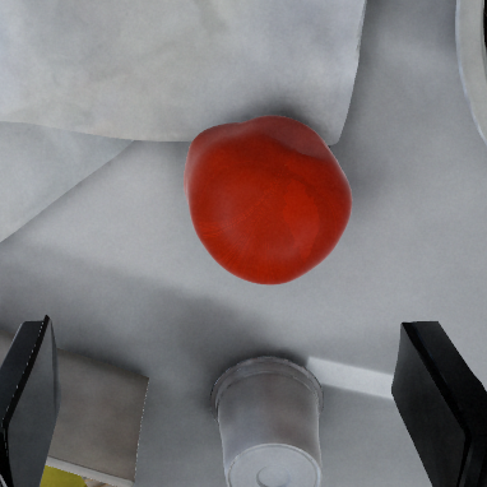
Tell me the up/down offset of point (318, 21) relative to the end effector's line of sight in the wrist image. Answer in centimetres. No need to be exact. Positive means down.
-6
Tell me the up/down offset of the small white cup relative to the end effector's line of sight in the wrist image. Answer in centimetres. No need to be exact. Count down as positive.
+8
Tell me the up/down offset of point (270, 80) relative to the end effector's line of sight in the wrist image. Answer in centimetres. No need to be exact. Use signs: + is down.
-5
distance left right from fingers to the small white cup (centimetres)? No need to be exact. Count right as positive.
+2
